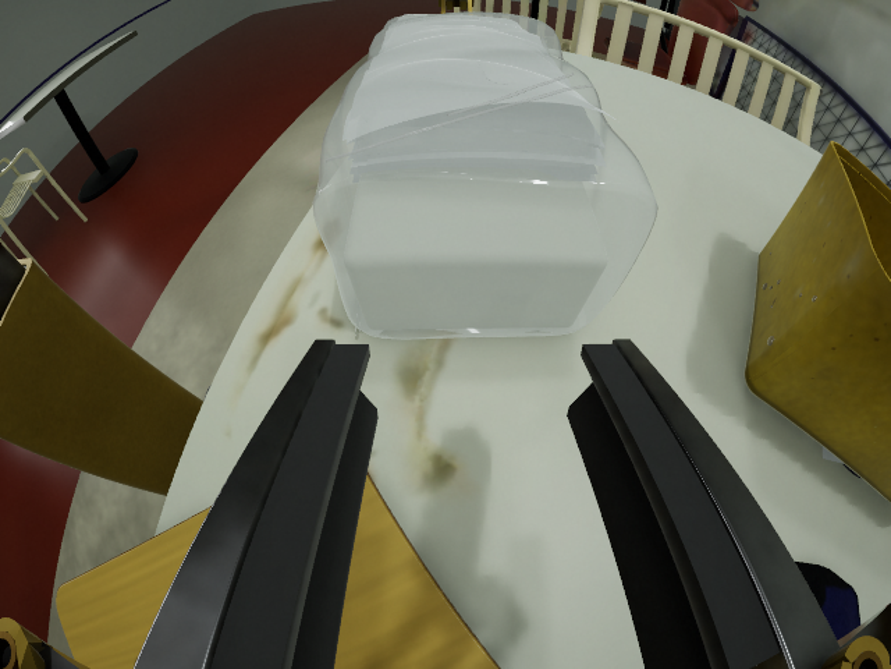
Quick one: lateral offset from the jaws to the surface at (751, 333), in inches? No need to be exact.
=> 6 in right
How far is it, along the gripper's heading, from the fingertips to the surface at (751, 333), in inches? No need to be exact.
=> 3 in
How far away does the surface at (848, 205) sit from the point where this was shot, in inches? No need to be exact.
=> 4 in
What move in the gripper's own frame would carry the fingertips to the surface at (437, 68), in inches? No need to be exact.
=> 0 in left, 3 in up, 4 in forward
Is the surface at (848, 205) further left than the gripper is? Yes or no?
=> No
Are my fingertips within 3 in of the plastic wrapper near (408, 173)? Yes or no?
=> Yes
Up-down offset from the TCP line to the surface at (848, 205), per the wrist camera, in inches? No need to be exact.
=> 2 in up
